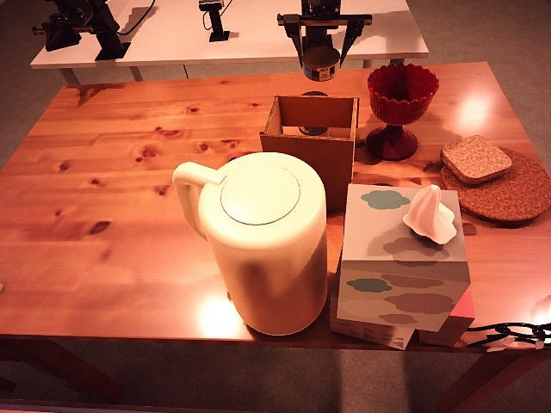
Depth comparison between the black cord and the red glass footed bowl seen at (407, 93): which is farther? the red glass footed bowl
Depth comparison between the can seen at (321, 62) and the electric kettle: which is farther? the can
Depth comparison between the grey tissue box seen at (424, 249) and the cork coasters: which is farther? the cork coasters
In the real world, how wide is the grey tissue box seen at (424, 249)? 11.7 centimeters
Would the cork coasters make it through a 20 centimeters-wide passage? yes
